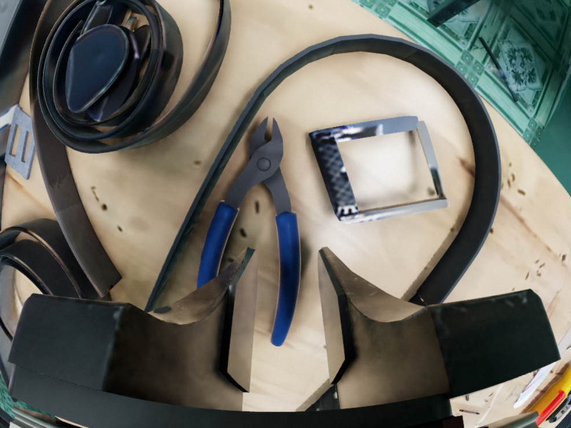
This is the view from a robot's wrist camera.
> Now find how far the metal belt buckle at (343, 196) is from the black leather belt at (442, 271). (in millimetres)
79 mm
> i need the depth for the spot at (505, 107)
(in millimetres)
639 mm
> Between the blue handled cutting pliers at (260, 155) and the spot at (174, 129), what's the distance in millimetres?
48 mm
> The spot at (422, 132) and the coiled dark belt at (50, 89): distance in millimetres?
200 mm
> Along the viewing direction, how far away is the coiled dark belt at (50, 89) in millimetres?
120 mm
